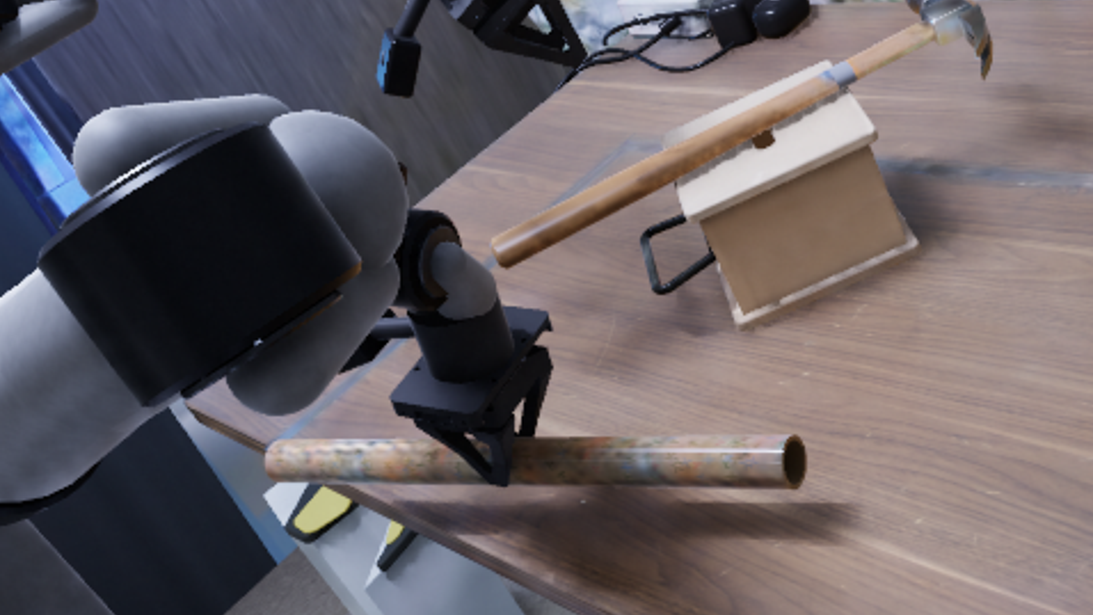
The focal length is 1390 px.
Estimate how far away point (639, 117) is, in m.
1.45
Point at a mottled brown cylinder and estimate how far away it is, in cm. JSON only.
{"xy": [572, 460], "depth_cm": 89.4}
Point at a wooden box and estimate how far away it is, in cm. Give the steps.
Location: (819, 163)
Endpoints: (711, 250), (879, 171)
Apparent size = √((879 − 711)² + (250 − 171)²) = 186 px
True size ≈ 13.5 cm
Distance from the camera = focal length × true size / apparent size = 1390 × 13.5 / 186 = 100.9 cm
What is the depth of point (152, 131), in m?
0.46
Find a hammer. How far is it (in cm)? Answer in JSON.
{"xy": [625, 186], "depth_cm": 102.6}
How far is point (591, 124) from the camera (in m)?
1.49
